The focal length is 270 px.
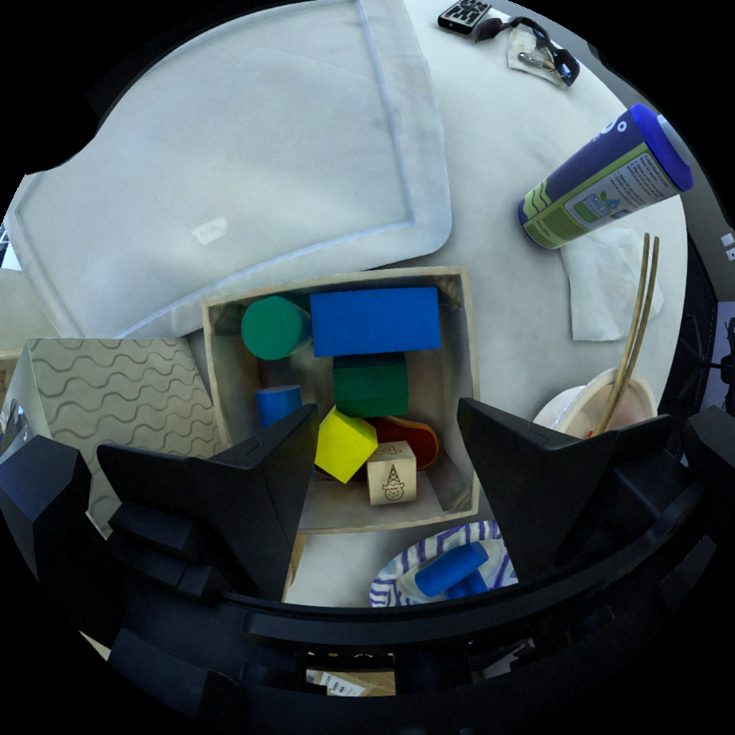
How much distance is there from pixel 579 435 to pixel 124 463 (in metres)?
0.277

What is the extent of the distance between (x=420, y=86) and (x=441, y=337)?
0.511 feet

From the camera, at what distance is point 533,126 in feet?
0.528

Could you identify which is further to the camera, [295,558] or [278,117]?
[295,558]

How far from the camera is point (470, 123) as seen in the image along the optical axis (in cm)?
16.2

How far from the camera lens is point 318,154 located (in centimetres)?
11.5

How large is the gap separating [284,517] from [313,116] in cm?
18.0

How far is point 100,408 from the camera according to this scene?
0.081 metres

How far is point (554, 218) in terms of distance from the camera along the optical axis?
13.3 centimetres

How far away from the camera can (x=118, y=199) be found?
0.094m

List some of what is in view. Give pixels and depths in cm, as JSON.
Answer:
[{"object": "long blue block", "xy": [352, 331], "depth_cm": 12.1}, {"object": "green cylinder", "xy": [283, 329], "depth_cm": 11.7}, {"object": "chopstick", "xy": [623, 367], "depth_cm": 11.4}, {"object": "cream cube block", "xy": [383, 477], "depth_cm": 14.0}, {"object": "blue cylinder", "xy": [452, 565], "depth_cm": 16.7}, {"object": "blue spray bottle", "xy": [619, 192], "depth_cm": 7.5}]

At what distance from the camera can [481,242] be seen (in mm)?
173

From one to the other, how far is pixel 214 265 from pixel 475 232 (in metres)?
0.182

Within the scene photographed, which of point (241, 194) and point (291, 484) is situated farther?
point (241, 194)

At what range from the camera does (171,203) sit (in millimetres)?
110

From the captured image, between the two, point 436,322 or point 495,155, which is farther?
point 495,155

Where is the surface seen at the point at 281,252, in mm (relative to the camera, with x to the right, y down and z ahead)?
(-53, -70, 149)

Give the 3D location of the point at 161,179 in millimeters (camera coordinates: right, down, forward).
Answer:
(-120, -110, 98)
